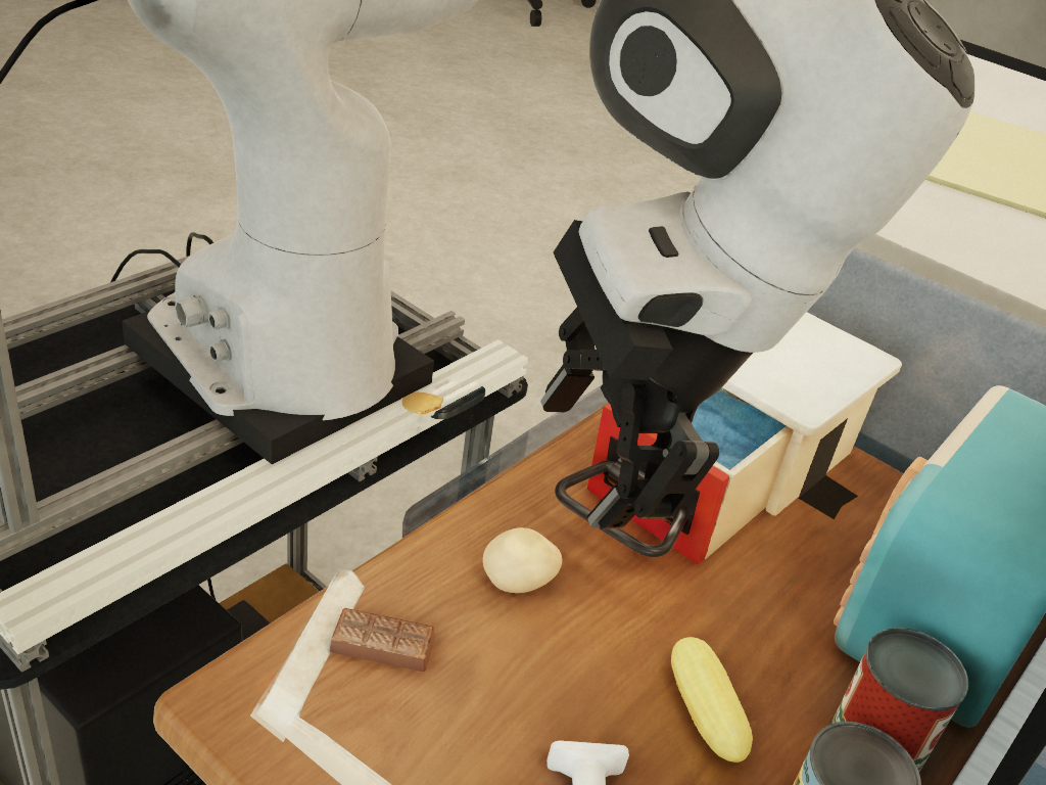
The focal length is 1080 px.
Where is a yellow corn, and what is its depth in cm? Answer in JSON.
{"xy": [734, 740], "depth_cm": 66.5}
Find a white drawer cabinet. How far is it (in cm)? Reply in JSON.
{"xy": [818, 380], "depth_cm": 86.3}
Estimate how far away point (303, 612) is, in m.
0.736
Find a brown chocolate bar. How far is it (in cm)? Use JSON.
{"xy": [395, 648], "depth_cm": 70.7}
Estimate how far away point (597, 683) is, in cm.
72.0
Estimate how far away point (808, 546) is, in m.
0.855
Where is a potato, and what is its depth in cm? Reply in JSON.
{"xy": [514, 566], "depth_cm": 75.0}
